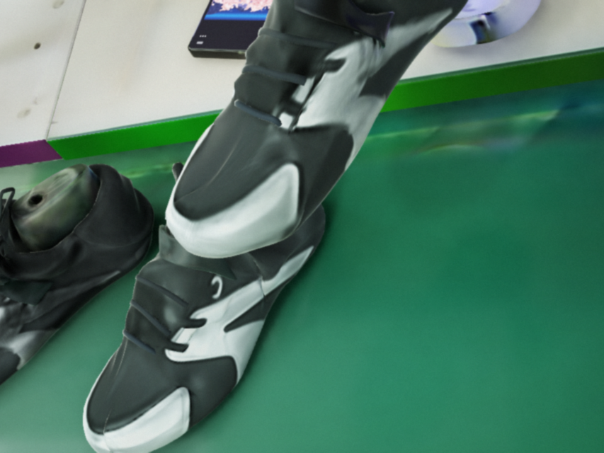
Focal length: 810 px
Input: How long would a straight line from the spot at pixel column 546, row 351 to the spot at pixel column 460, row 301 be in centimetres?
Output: 6.6 cm
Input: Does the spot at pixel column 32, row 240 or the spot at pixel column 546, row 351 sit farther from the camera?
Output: the spot at pixel column 32, row 240
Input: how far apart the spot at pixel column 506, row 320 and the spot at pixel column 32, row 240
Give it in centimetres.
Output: 34.1 cm
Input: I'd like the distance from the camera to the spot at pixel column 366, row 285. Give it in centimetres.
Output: 57.1 cm
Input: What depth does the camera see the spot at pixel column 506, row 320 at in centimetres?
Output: 52.5 cm
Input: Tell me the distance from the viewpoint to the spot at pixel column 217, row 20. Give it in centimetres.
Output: 68.5 cm
